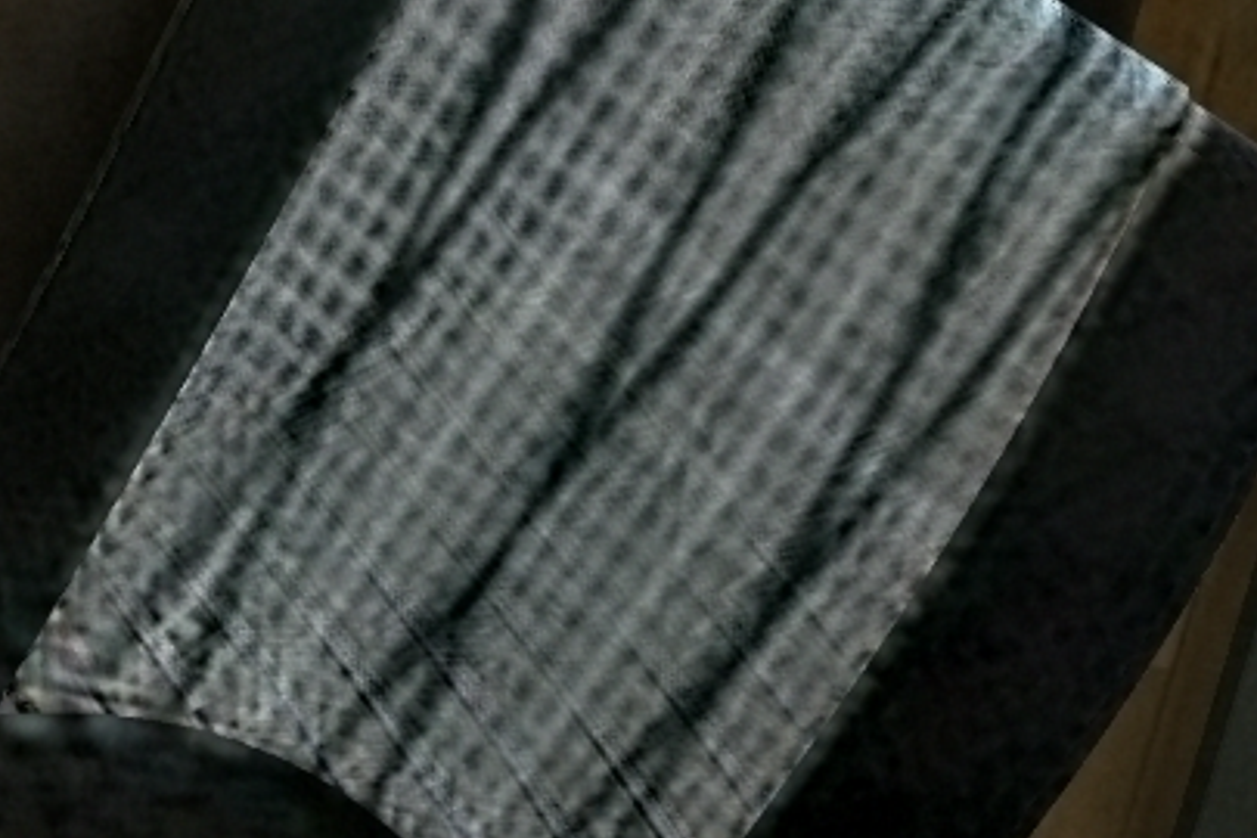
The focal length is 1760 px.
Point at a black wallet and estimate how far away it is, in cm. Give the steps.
Pixel: (339, 690)
Edge pixels: (99, 158), (1061, 794)
Size in the image = sqrt((1061 - 99)^2 + (794 - 158)^2) = 1153 px
Actual size: about 9.0 cm
Depth = focal length * actual size / size in the image = 1760 * 9.0 / 1153 = 13.7 cm
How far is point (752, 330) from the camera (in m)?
0.132
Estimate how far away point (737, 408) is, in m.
0.132
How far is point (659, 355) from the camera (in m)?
0.133
